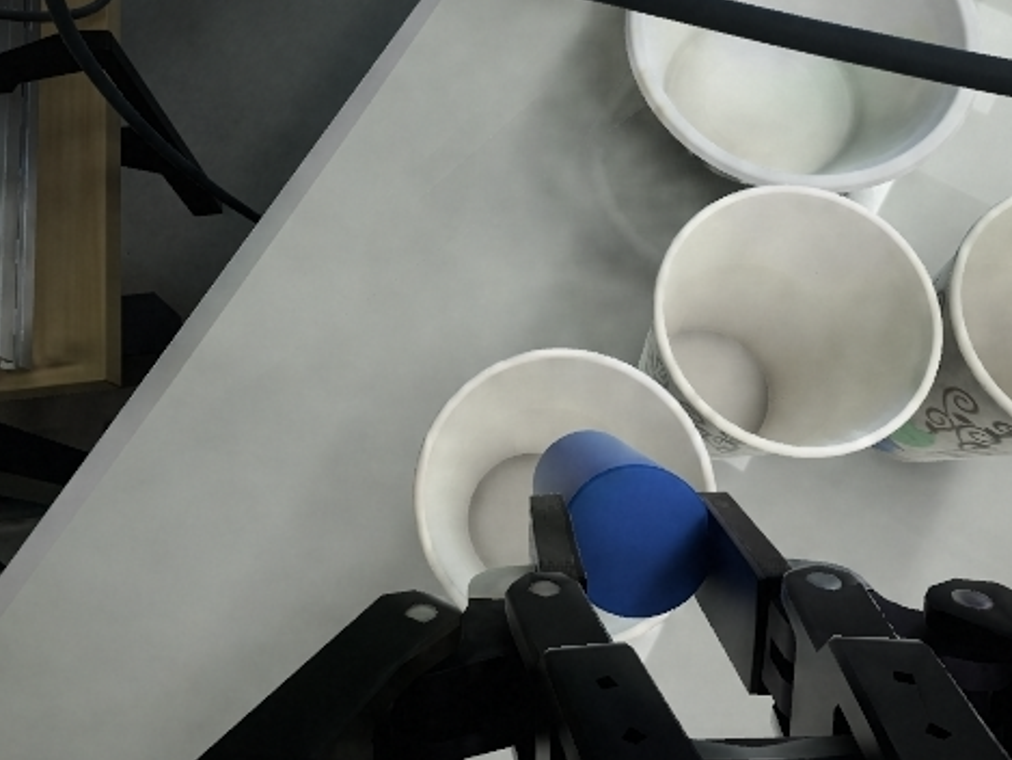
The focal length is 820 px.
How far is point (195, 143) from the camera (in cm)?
138.8
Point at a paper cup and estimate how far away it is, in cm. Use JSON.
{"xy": [849, 355], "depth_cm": 29.6}
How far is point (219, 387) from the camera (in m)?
0.366
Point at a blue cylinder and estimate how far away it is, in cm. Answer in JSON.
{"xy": [616, 501], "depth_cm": 15.4}
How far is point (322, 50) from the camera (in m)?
1.435
